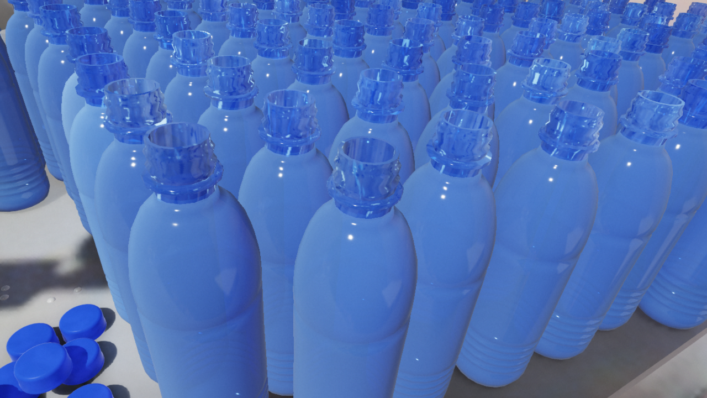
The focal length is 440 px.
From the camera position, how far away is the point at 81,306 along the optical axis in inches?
13.25

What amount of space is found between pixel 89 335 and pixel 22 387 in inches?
2.20

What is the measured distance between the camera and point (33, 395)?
285 mm

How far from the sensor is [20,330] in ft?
1.026

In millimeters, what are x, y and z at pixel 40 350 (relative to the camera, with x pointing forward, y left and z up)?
(282, 199, -96)

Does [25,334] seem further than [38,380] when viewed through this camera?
Yes

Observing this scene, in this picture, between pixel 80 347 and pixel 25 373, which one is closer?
pixel 25 373

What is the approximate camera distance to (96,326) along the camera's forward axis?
0.327 m

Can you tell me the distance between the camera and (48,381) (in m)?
0.271

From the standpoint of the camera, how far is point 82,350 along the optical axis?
303 mm

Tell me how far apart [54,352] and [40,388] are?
0.021m

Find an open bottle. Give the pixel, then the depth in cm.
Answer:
[367, 273], 17.5 cm

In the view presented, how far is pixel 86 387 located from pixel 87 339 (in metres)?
0.039

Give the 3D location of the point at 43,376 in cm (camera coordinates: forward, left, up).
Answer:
(26.8, 18.8, -10.7)

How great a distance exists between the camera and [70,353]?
0.985ft

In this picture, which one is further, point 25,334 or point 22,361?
point 25,334

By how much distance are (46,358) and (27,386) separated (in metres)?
0.017

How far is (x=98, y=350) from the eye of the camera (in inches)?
12.01
